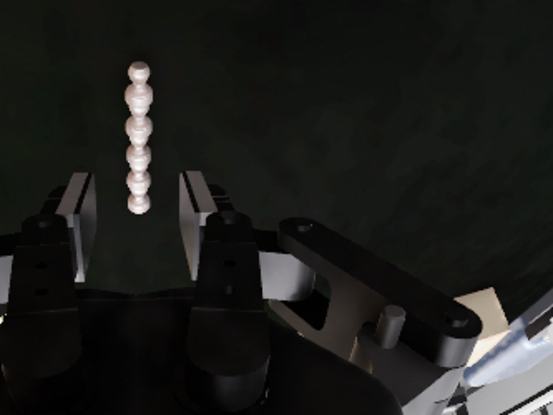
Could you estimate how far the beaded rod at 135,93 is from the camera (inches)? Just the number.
6.1
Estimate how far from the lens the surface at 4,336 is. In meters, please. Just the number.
0.055
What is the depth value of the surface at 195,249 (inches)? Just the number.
5.0
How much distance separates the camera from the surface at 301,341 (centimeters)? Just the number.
7.8
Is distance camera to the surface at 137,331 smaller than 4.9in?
yes
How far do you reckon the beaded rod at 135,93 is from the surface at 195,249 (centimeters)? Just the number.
6.8
